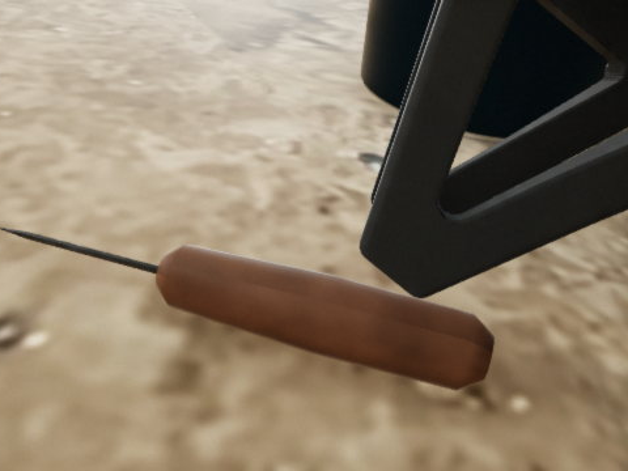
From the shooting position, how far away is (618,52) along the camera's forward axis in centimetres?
16.3

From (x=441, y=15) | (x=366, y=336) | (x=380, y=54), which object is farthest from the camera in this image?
(x=380, y=54)

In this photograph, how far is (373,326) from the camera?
0.506 ft

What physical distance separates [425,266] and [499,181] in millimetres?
53

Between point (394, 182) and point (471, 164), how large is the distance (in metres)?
0.054

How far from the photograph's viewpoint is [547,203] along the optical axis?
0.117 metres

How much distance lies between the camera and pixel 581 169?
0.374ft

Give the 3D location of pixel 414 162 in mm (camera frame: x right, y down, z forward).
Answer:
(16, -12, 120)

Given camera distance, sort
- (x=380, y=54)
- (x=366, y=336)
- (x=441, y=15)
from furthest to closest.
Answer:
(x=380, y=54) > (x=366, y=336) > (x=441, y=15)

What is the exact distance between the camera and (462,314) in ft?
0.516

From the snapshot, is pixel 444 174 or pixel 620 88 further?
pixel 620 88

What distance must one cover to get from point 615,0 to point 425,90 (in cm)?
7.2

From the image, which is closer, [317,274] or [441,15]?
[441,15]

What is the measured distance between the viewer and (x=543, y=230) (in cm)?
11.9

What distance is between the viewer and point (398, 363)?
0.509 ft

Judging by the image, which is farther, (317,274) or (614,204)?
(317,274)

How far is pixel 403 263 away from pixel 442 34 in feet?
0.125

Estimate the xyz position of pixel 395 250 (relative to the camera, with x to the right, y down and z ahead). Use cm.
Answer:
(1.4, 0.3, 12.6)

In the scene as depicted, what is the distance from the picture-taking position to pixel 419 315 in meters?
0.155

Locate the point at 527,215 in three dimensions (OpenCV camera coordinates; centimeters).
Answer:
(3.4, -0.3, 11.9)

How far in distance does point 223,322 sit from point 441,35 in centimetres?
8.2

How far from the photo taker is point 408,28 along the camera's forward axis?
298 millimetres
